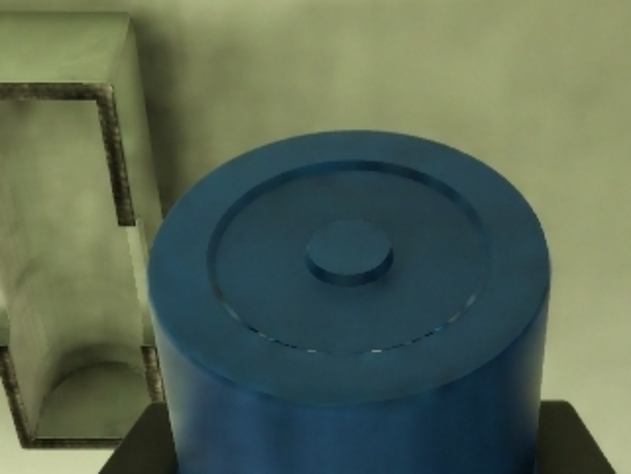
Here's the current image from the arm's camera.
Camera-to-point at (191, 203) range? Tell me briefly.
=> 4.5 inches or so.
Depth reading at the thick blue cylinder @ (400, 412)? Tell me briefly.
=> It's about 3.9 inches away.
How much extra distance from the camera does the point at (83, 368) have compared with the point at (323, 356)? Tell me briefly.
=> Roughly 3.0 inches.
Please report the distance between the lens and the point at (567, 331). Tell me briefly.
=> I'd say 6.7 inches.
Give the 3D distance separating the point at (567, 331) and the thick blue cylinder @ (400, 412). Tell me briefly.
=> roughly 3.0 inches
